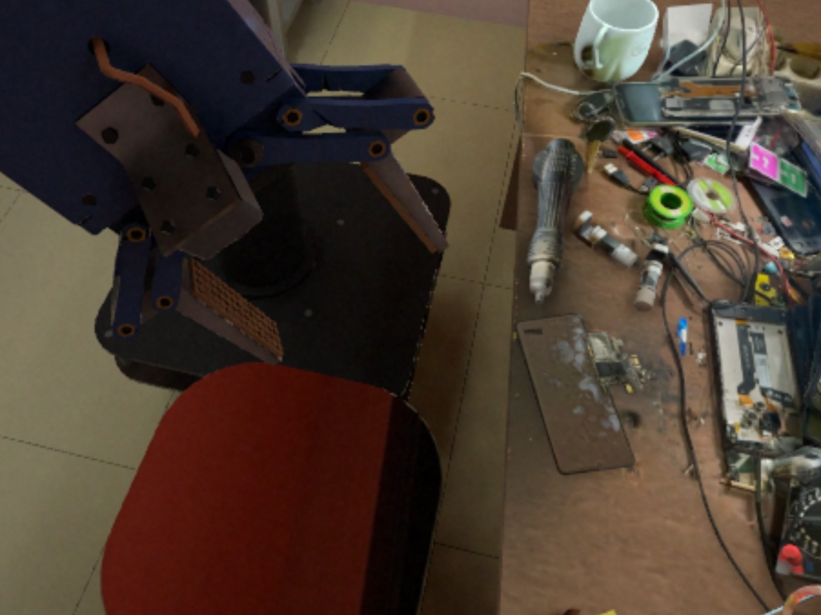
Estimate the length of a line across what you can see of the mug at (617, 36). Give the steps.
True size ≈ 9.0 cm
Edge pixels: (580, 24), (649, 47)
Apparent size = sqrt((649 - 580)^2 + (47 - 24)^2) = 73 px
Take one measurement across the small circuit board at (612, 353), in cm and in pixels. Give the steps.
True size ≈ 6.6 cm
Edge pixels: (604, 331), (627, 392)
Apparent size = sqrt((627 - 604)^2 + (392 - 331)^2) = 65 px
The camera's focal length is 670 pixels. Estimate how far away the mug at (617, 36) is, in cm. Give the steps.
Depth = focal length * true size / apparent size = 670 * 9.0 / 73 = 82.6 cm
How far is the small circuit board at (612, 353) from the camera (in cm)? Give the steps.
Depth = focal length * true size / apparent size = 670 * 6.6 / 65 = 68.0 cm
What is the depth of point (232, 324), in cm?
26.6
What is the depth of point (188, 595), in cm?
76.4
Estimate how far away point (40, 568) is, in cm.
123.9
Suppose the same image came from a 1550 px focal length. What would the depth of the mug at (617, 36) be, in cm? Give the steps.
Depth = focal length * true size / apparent size = 1550 * 9.0 / 73 = 191.1 cm
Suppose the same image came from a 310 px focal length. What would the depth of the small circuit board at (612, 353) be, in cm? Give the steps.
Depth = focal length * true size / apparent size = 310 * 6.6 / 65 = 31.5 cm
